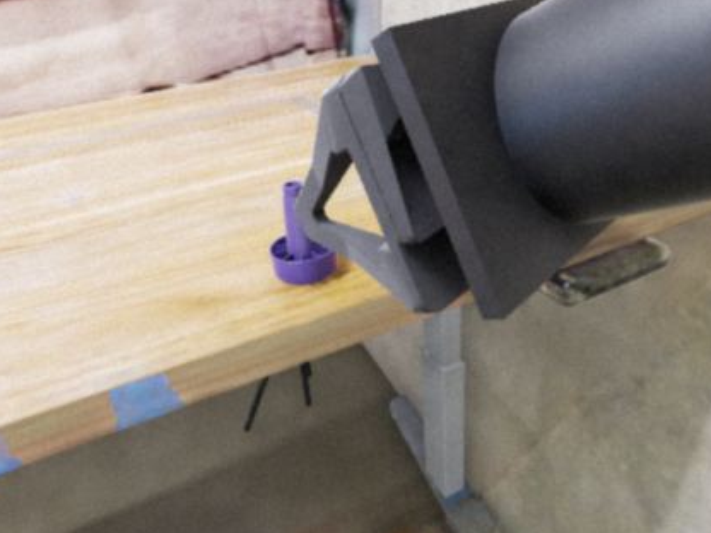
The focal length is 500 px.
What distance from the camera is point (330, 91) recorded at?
127 mm

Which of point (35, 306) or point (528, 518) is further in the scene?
point (528, 518)

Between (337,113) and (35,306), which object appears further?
(35,306)

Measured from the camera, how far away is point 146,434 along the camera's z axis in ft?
4.42

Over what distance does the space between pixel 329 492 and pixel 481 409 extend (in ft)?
1.41

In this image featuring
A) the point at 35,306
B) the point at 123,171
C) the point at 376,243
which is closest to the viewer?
the point at 376,243

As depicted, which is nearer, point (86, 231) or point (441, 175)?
point (441, 175)

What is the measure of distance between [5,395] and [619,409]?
619mm

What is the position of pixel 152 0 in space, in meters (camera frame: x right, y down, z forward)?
(-0.318, -0.417, 0.784)

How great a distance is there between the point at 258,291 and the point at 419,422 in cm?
107.1

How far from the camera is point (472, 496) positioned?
1.07m

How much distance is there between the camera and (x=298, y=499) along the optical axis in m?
1.14

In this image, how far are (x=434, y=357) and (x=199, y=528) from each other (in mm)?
657

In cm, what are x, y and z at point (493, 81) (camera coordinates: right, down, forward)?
(3.2, -4.3, 11.7)

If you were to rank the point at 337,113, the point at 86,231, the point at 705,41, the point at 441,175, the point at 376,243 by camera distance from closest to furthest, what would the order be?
the point at 705,41 < the point at 441,175 < the point at 337,113 < the point at 376,243 < the point at 86,231

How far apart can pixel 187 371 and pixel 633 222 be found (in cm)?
26.5

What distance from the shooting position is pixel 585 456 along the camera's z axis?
0.69m

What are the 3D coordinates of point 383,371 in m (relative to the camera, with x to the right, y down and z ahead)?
(0.081, 0.301, 1.452)

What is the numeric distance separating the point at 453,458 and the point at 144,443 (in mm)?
812

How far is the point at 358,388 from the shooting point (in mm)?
1416

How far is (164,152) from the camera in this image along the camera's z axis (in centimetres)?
50.6

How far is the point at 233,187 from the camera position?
15.77 inches

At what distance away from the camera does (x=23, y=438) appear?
204mm
